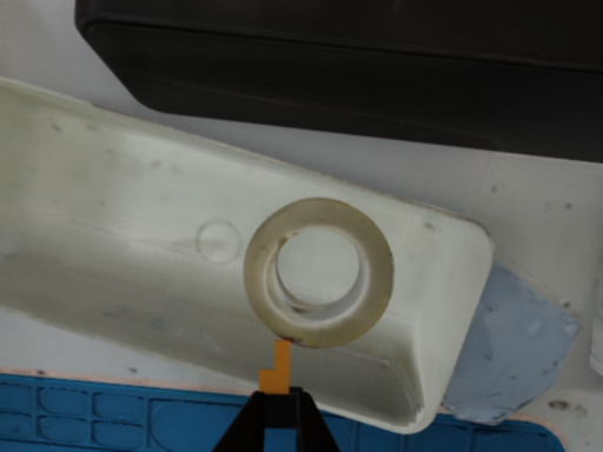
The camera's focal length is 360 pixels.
Say the depth of the spot at pixel (x=293, y=353).
a. 66 cm b. 33 cm c. 16 cm
c
From the camera, how far is the clear tape roll near (x=291, y=325)?
a. 15 cm b. 26 cm
a
Depth-wise, which is further back, the spot at pixel (x=330, y=192) or the spot at pixel (x=424, y=396)?
a. the spot at pixel (x=330, y=192) b. the spot at pixel (x=424, y=396)
a
Which object has the greater depth, the spot at pixel (x=156, y=8) or the spot at pixel (x=87, y=317)?
a. the spot at pixel (x=87, y=317) b. the spot at pixel (x=156, y=8)
a
